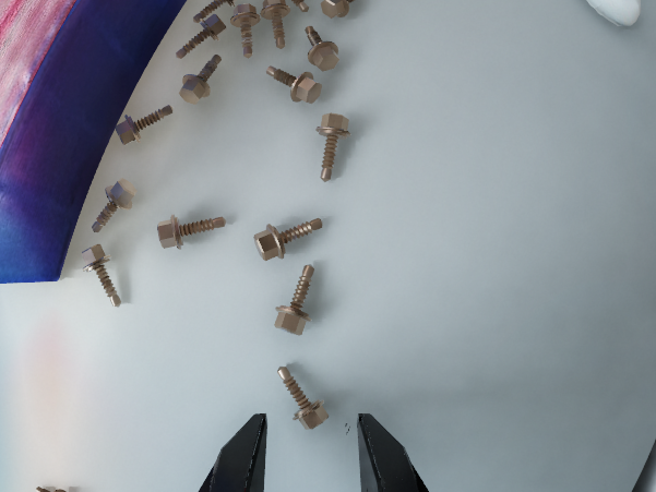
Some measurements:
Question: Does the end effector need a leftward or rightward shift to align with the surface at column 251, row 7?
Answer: I'm going with left.

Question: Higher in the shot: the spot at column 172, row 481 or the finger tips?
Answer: In the shot, the finger tips appear higher than the spot at column 172, row 481.

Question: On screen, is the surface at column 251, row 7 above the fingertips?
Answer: Yes.

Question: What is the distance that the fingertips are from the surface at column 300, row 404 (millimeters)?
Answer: About 6 millimeters straight-line.

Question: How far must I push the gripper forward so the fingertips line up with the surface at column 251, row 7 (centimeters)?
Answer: 7.3 centimeters forward.

